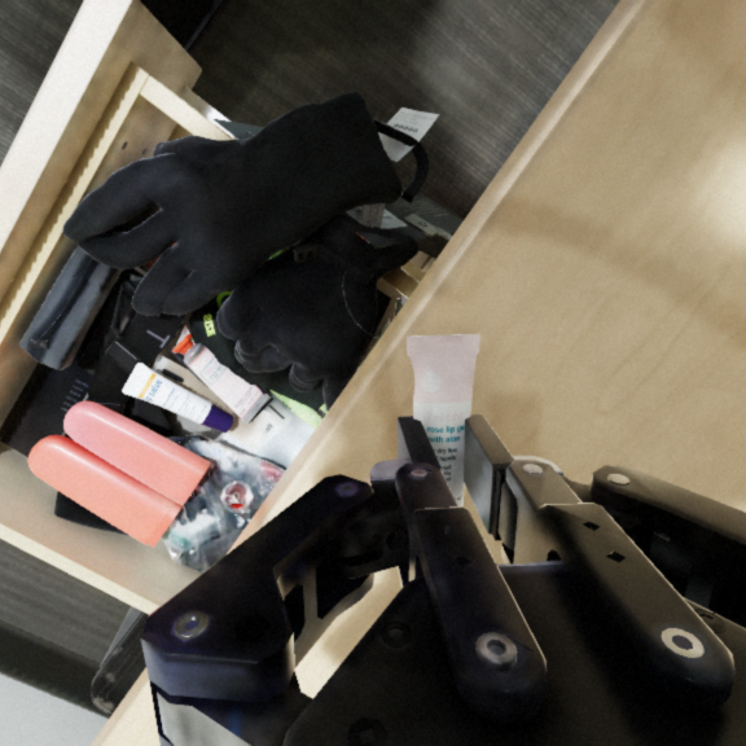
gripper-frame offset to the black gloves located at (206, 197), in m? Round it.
left 0.11, up 0.08, forward 0.14
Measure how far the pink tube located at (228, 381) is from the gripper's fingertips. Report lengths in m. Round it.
0.25
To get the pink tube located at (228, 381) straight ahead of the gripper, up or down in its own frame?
down
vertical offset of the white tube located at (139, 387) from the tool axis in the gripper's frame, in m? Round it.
down 0.05
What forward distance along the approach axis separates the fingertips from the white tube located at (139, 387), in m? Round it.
0.20
